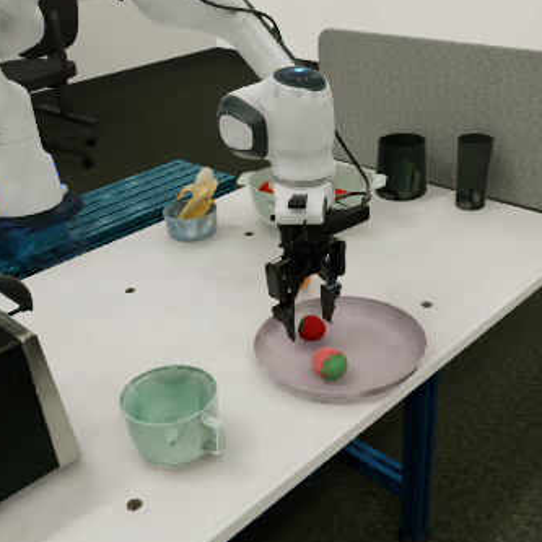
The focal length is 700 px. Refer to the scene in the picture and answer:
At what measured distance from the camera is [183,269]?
4.514 feet

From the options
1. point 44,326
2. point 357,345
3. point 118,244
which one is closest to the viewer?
point 357,345

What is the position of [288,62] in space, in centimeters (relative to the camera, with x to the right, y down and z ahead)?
(2.7, -30.2, 105.0)

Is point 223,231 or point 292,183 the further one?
point 223,231

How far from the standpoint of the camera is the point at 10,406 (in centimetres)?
81.1

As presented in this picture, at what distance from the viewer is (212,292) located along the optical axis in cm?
128.8

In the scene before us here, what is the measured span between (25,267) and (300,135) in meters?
0.75

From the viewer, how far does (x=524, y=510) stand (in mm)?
1506

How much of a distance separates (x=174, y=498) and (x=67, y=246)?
2.534 feet

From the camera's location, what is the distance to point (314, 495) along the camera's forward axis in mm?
1593

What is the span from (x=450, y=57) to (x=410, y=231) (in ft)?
1.28

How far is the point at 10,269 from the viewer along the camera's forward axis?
1.43 m

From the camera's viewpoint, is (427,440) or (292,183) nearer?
(292,183)

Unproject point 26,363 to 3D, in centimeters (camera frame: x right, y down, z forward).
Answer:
(-27.9, 10.7, 81.0)

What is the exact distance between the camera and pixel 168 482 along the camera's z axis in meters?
0.87

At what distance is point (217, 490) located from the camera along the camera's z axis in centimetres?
85.0

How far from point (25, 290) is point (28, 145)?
539mm
